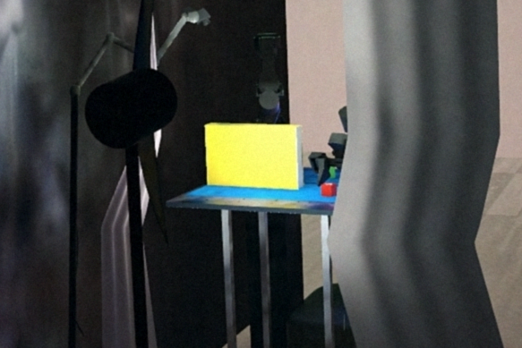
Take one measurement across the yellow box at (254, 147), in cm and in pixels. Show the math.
Physical span ≈ 17.0 cm
Endpoints: (253, 186), (255, 124)
Span in pixels = √((255 − 253)² + (186 − 124)²) = 62 px
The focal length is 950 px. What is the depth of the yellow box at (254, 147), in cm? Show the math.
Distance from the camera = focal length × physical span / span in pixels = 950 × 17.0 / 62 = 260.5 cm
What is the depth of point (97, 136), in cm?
172.5
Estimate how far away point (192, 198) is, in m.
2.464
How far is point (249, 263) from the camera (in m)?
3.107
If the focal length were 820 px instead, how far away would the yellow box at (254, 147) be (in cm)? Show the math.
Distance from the camera = focal length × physical span / span in pixels = 820 × 17.0 / 62 = 224.8 cm
